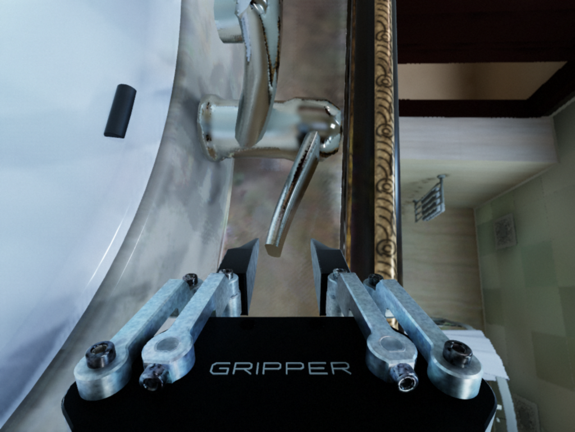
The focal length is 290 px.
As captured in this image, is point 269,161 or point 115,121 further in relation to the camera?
point 269,161

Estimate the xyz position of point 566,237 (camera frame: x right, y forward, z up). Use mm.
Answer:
(267, 273, -21)

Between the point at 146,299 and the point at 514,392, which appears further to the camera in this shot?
the point at 514,392

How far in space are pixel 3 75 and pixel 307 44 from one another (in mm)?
310

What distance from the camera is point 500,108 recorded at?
316 millimetres

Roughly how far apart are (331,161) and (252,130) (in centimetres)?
12.8

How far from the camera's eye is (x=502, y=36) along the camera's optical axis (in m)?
0.340

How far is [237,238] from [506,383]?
27.9cm

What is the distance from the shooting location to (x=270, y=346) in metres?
0.075

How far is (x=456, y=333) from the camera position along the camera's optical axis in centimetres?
26.1

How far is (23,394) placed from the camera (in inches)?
4.49

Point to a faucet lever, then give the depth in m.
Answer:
[275, 239], 0.179 m

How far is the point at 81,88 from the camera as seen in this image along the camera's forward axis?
0.207 metres

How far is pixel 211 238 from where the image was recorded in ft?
0.926

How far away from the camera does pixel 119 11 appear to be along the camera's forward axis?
0.215m

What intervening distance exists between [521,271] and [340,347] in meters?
0.286

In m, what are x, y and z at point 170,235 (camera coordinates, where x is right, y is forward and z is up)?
(-0.084, 0.205, -0.014)

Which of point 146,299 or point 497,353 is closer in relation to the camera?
point 146,299
